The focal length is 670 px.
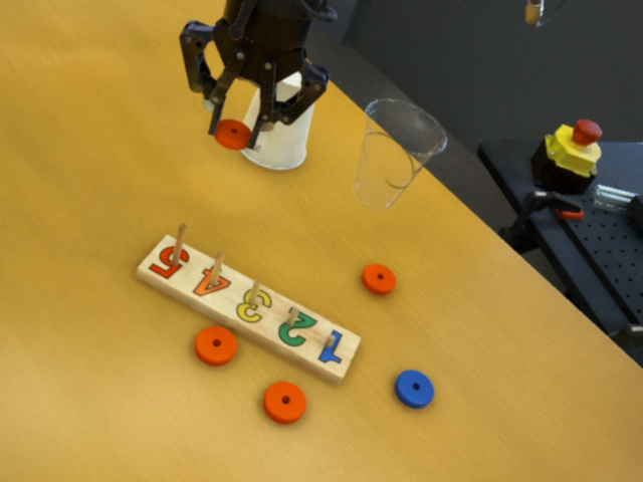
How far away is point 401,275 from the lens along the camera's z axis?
73.5cm

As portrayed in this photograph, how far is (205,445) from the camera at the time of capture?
1.764 ft

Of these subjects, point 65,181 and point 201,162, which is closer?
point 65,181

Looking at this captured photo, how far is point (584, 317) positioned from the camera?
77.8 cm

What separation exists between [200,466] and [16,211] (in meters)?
0.305

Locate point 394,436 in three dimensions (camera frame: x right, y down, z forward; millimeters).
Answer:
(64, 173, 595)

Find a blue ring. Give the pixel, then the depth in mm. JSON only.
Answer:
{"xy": [407, 378], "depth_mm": 630}

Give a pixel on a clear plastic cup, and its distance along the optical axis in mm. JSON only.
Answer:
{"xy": [378, 179], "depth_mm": 752}

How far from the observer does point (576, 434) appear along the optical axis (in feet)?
2.157

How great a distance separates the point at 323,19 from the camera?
0.493 m

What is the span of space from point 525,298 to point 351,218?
22.0 centimetres

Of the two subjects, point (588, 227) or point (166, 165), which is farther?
point (588, 227)

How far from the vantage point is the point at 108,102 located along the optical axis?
78.6cm

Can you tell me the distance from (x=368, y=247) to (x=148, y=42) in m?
0.416

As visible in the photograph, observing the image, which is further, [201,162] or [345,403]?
[201,162]

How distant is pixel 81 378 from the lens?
1.789ft

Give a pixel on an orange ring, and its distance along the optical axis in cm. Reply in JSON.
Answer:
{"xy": [226, 133], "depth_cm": 65.7}

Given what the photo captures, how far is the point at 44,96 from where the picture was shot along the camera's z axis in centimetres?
76.1

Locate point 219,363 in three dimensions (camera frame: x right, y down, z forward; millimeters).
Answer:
(-89, 106, 584)

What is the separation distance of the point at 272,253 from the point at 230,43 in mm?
220

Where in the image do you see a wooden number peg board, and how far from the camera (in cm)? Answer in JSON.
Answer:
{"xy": [274, 330], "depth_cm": 61.8}
